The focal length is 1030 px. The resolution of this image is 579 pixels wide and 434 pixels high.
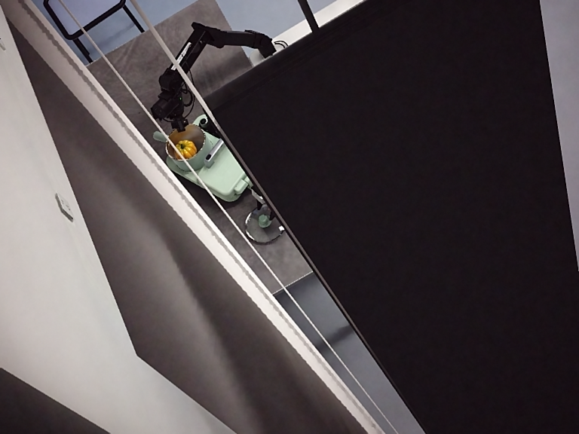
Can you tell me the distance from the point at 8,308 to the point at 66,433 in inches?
12.84

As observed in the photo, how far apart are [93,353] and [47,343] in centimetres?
33.0

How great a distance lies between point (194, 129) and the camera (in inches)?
152.21

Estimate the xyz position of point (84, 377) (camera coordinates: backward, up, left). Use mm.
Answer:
(-2642, -412, 529)

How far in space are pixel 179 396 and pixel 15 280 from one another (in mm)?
1096

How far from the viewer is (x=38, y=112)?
383.9 centimetres

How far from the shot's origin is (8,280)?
98.46 inches

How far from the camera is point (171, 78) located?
3.613 meters

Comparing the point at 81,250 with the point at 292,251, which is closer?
the point at 81,250

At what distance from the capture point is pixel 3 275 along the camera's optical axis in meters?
2.486

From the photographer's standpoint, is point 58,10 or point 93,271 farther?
point 58,10

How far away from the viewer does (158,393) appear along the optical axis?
10.682 ft

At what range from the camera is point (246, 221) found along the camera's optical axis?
3.733 meters

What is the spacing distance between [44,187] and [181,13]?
128.9 cm

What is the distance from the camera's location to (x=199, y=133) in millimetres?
3882

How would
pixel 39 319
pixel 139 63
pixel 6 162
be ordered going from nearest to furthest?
1. pixel 39 319
2. pixel 6 162
3. pixel 139 63

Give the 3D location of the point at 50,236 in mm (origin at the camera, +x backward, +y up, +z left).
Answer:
(-3067, -57, 715)

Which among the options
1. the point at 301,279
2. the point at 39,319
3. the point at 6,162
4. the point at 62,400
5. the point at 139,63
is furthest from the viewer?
the point at 139,63

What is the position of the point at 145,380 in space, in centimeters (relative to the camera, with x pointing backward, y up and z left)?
(-319.9, -50.9, 44.8)

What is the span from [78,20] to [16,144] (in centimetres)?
176.5

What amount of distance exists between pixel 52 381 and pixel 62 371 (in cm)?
10.8

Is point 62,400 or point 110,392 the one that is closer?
point 62,400

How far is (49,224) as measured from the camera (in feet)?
10.280
